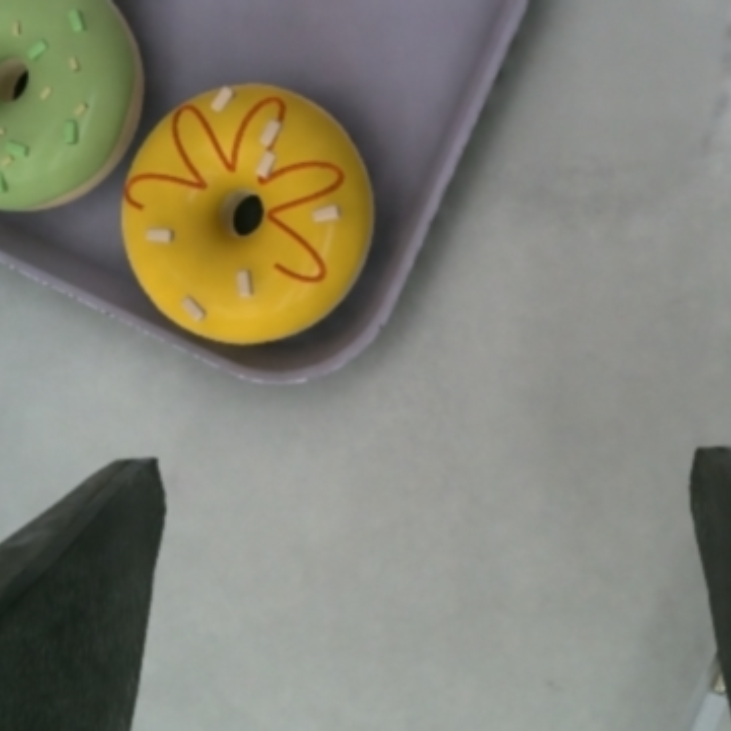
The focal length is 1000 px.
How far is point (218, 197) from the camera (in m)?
0.258
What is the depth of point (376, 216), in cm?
27.1
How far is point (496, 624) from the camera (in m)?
0.264
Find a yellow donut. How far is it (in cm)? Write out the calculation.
Position in the image: (287, 130)
Opposite edges: (247, 83), (247, 343)
Size in the image = 343 − 83 = 260 px
Physical size ≈ 6.6 cm
Depth = focal length × physical size / size in the image = 1000 × 6.6 / 260 = 25.4 cm
